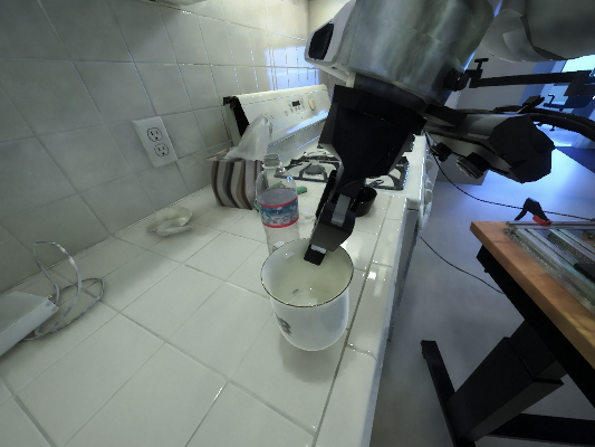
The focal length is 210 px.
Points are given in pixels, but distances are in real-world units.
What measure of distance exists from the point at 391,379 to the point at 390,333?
24.0cm

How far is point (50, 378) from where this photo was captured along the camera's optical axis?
276 mm

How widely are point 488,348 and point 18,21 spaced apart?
6.085 feet

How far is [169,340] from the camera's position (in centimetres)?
29.7

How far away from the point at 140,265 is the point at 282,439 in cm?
39.1

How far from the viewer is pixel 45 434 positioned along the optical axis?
0.232 metres

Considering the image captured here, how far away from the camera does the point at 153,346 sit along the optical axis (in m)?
0.292

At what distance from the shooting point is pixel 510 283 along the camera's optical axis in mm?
469

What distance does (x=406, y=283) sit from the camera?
138.7cm

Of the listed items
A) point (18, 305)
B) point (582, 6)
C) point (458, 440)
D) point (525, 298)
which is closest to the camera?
point (582, 6)

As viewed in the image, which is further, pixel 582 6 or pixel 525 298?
pixel 525 298

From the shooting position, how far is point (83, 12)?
1.386ft

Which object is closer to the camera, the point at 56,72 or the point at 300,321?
the point at 300,321

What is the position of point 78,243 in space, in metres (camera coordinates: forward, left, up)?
(0.485, 0.462, -0.042)

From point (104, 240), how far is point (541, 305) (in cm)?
95.8

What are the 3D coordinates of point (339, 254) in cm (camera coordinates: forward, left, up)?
(22.2, -4.9, -3.3)

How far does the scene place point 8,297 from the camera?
351 mm

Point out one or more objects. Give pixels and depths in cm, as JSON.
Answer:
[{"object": "clear plastic water bottle", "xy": [272, 195], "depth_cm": 29.4}, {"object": "pulled tissue", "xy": [257, 129], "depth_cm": 49.3}, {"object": "white mug", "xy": [306, 295], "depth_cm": 27.0}, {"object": "oven door", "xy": [414, 243], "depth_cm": 62.5}, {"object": "burner grate", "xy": [401, 183], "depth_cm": 61.2}]
